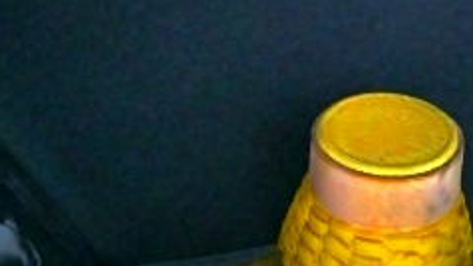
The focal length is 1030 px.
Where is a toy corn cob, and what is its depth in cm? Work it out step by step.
Location: (388, 225)
Endpoints: (280, 231), (470, 231)
Apparent size = 470 - 280 = 190 px
Real size: about 3.5 cm
Depth = focal length * real size / apparent size = 1030 * 3.5 / 190 = 19.0 cm
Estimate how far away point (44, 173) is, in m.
0.23
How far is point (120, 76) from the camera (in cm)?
21.9
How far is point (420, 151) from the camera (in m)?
0.18
